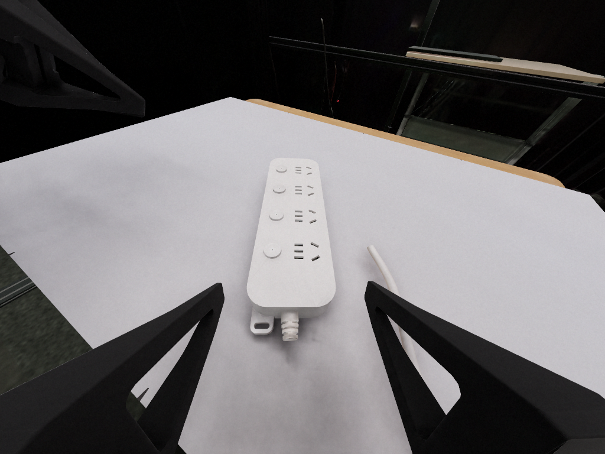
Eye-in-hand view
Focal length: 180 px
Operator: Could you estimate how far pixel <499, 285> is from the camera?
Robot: 0.177 m, roughly.
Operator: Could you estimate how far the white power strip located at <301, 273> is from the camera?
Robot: 0.139 m, roughly.
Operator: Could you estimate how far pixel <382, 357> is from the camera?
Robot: 0.091 m, roughly.
